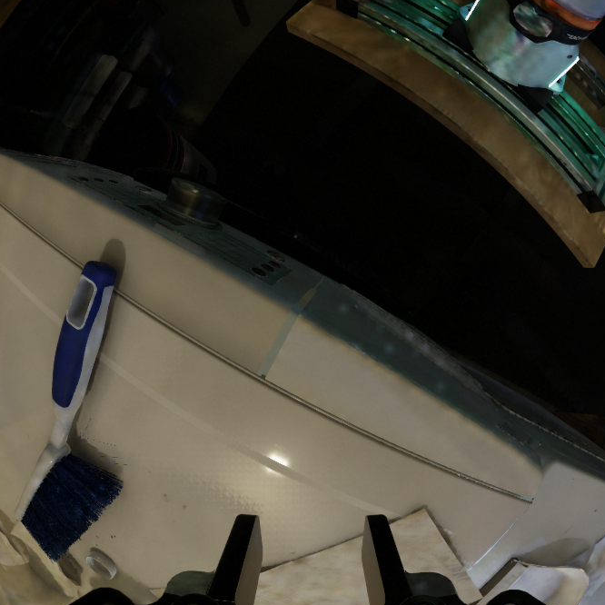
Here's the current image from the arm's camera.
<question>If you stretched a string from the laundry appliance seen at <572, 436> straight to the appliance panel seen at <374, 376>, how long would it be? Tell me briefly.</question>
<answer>roughly 72.8 cm</answer>
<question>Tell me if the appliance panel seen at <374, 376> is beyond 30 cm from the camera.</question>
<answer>no</answer>
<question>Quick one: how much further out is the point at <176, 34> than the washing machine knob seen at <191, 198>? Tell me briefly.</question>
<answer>Roughly 94.3 cm.</answer>
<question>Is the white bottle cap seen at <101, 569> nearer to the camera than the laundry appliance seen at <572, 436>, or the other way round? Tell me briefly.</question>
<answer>the white bottle cap</answer>
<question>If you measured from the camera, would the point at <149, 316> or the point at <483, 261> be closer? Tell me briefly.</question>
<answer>Pretty sure it's the point at <149, 316>.</answer>
